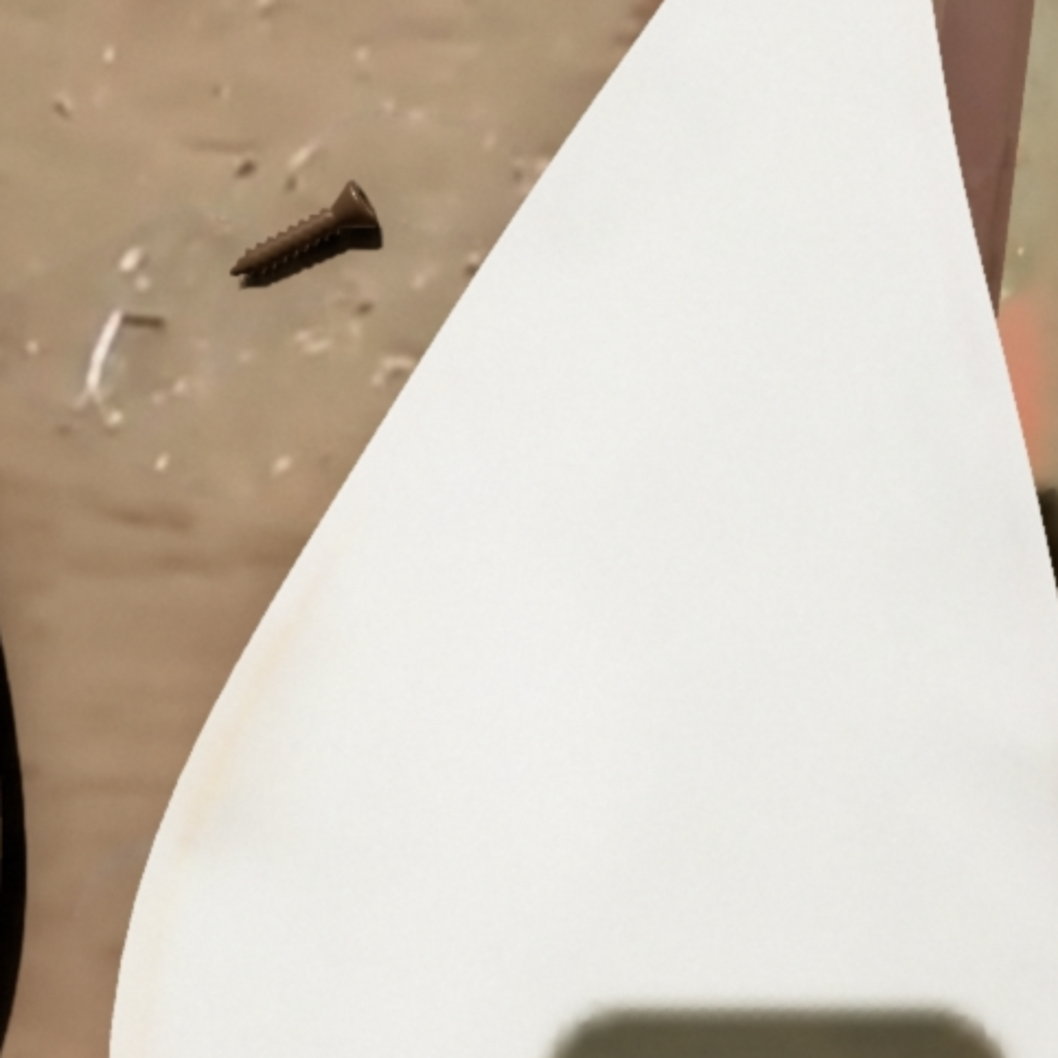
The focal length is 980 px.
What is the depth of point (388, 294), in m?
0.127
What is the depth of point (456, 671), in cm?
9.0
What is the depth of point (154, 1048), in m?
0.086
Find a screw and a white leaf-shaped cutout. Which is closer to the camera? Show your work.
Screw: at (290, 242), depth: about 12.5 cm
White leaf-shaped cutout: at (601, 1039), depth: about 8.6 cm
Comparison: 8.6 < 12.5
Closer to the camera: white leaf-shaped cutout
